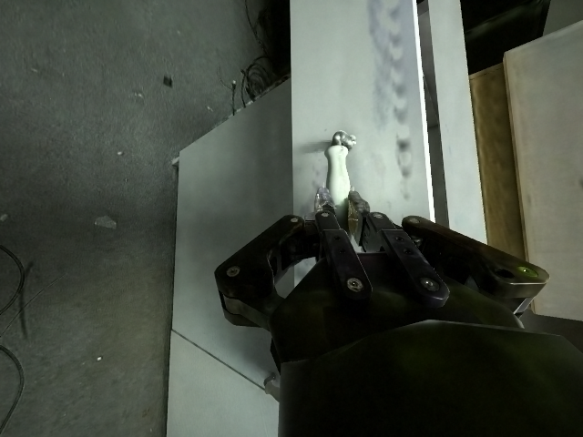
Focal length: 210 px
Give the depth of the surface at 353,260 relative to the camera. About 0.084 metres
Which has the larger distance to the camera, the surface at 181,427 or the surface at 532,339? The surface at 181,427
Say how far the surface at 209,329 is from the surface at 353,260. About 0.587 metres
